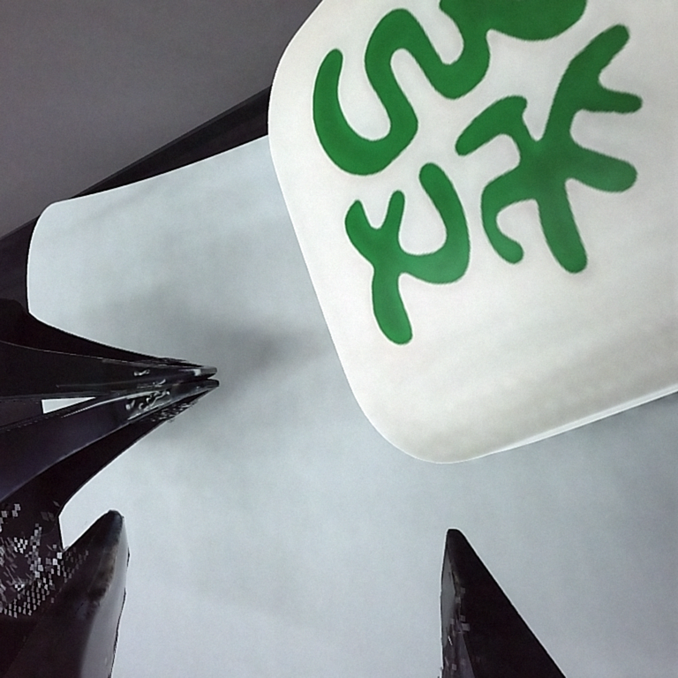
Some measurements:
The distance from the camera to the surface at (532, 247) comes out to 4.0 inches.
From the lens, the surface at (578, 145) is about 3.7 inches away.
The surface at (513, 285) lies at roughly 4.2 inches from the camera.
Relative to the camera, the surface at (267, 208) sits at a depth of 9.8 inches.
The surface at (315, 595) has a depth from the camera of 9.8 inches.
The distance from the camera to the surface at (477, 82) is 4.1 inches.
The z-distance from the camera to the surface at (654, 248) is 3.6 inches.
